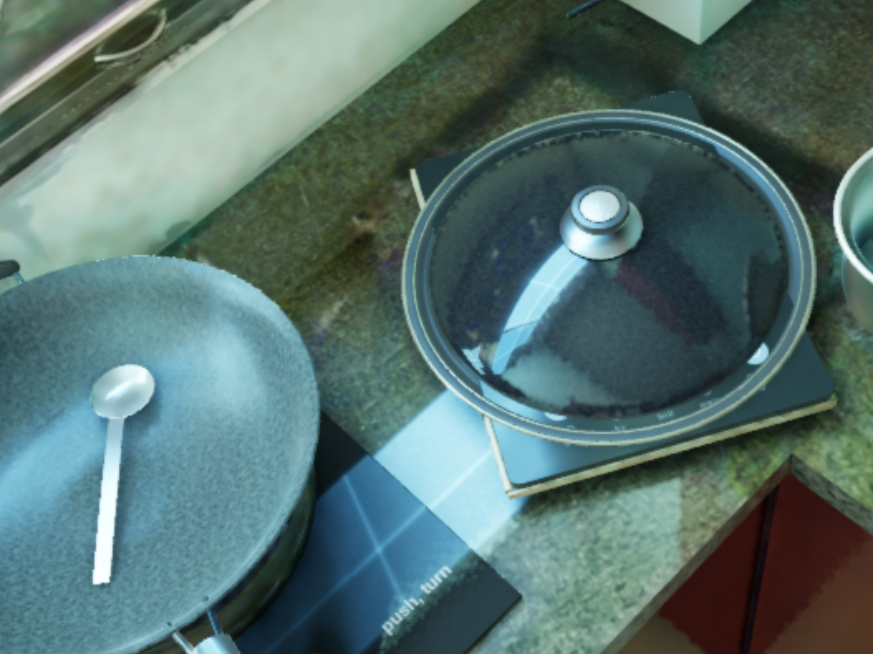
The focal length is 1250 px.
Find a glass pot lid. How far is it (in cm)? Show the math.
Location: (643, 322)
Edge pixels: (401, 278), (816, 278)
Size in pixels = 816 − 401 = 415 px
Actual size ≈ 36.2 cm
Depth = focal length × actual size / size in pixels = 1250 × 36.2 / 415 = 109.0 cm
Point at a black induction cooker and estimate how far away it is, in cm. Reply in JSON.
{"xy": [524, 461], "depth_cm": 101.7}
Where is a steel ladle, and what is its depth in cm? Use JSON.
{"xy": [116, 393], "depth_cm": 105.7}
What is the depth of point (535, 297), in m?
1.05
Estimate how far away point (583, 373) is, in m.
1.03
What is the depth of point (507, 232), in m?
1.10
